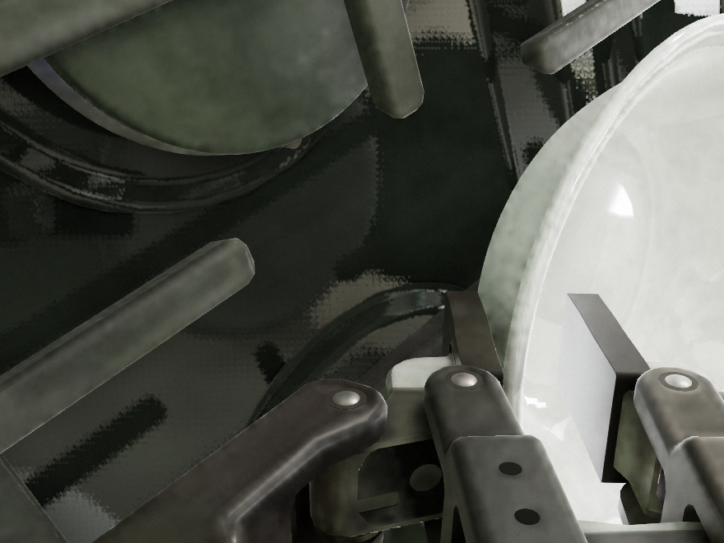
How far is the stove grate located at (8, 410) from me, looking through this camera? approximately 12.7 cm
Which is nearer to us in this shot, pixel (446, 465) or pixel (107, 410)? pixel (446, 465)
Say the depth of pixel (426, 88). approximately 25.8 cm
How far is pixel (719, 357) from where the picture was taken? approximately 24.4 cm
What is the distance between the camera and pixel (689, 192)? approximately 23.5 cm
